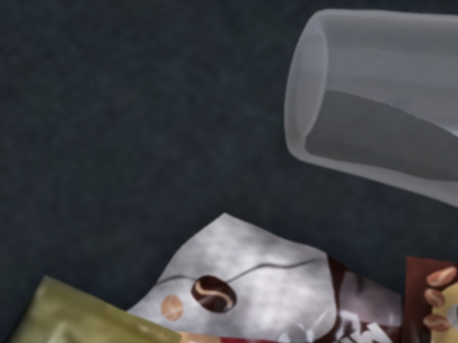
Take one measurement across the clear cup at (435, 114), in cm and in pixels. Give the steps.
True span ≈ 4.7 cm
Edge pixels: (432, 198), (440, 14)
Apparent span = sqrt((440 - 432)^2 + (198 - 14)^2) = 184 px
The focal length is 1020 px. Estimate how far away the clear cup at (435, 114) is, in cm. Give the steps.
Distance = focal length * true span / apparent span = 1020 * 4.7 / 184 = 26.1 cm
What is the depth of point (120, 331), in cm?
25.0
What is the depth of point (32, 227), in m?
0.287
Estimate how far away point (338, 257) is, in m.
0.279
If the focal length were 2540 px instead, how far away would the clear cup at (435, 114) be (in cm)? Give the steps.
Distance = focal length * true span / apparent span = 2540 * 4.7 / 184 = 64.9 cm
